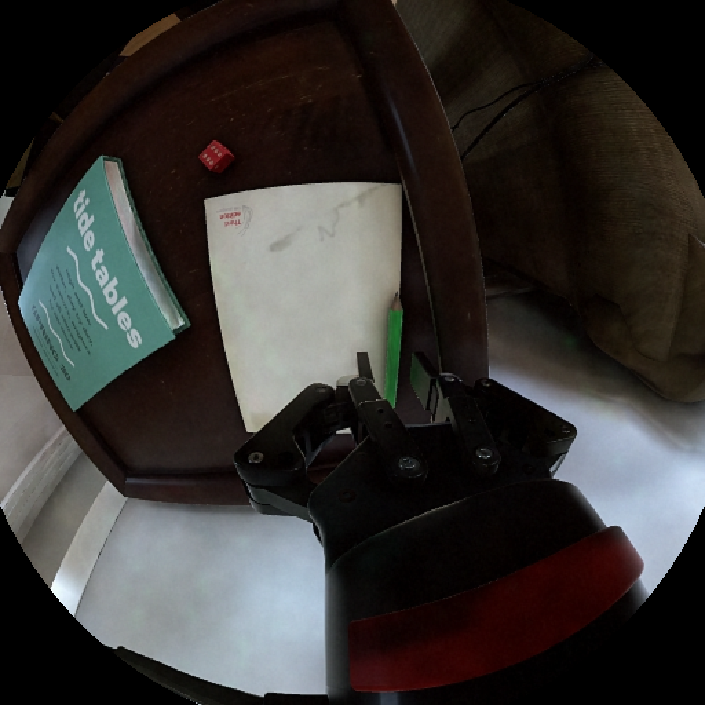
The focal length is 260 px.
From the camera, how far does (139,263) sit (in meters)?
0.134

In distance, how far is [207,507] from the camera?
0.279 meters

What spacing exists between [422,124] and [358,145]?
0.137 ft

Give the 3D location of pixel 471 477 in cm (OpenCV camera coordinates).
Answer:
(3.7, 3.9, 7.1)

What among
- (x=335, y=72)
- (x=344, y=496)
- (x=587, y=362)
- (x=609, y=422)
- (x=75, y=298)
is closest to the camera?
(x=344, y=496)

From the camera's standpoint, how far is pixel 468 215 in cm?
12.2

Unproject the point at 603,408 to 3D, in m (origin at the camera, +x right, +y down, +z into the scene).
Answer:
(0.339, 0.075, 0.237)

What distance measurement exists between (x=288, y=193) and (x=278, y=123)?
0.174 feet

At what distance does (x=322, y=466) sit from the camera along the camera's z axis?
23.3 centimetres

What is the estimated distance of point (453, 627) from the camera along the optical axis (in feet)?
0.060

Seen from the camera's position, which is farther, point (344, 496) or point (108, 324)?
point (108, 324)

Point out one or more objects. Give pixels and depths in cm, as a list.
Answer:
- green pencil (395, 331): 16.7 cm
- red die (211, 159): 11.3 cm
- teal book (86, 291): 13.0 cm

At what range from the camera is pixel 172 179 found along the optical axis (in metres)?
0.127

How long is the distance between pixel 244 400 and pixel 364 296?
12.4cm

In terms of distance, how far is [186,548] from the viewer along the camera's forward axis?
21.8 centimetres

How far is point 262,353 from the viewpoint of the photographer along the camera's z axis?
0.591ft

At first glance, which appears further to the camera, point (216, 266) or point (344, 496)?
point (216, 266)

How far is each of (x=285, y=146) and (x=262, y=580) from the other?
0.363 m
